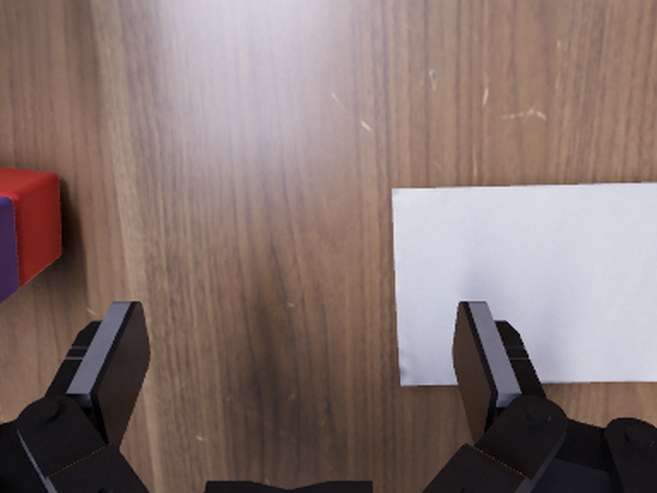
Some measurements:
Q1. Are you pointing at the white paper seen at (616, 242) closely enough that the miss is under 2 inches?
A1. No

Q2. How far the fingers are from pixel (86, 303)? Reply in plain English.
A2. Close to 6.9 inches.

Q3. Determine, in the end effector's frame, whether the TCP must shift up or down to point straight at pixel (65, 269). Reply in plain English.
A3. In the tool frame, pointing straight at pixel (65, 269) requires the gripper to move down.

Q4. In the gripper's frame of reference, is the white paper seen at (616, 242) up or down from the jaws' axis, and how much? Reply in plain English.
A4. The up/down move of the end effector in its own frame that lines it up with the white paper seen at (616, 242) is 1.5 inches down.

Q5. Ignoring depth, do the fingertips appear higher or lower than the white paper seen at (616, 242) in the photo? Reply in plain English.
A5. In the photo, the fingertips appear lower than the white paper seen at (616, 242).

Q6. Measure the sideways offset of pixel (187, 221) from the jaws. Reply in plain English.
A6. Close to 2.3 inches left.

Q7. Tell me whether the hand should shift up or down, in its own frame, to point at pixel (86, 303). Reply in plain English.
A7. For pointing at pixel (86, 303), the required vertical shift in the gripper frame is down.

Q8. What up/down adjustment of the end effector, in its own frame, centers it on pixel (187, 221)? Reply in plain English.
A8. The TCP, moving up or down in the gripper frame to center on pixel (187, 221), needs to go 1.3 inches down.

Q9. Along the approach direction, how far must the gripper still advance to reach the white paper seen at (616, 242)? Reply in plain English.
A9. The white paper seen at (616, 242) is 4.3 inches ahead.

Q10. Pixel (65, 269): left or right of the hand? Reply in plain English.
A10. It's left for pixel (65, 269).

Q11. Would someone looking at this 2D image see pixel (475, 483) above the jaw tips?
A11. No.

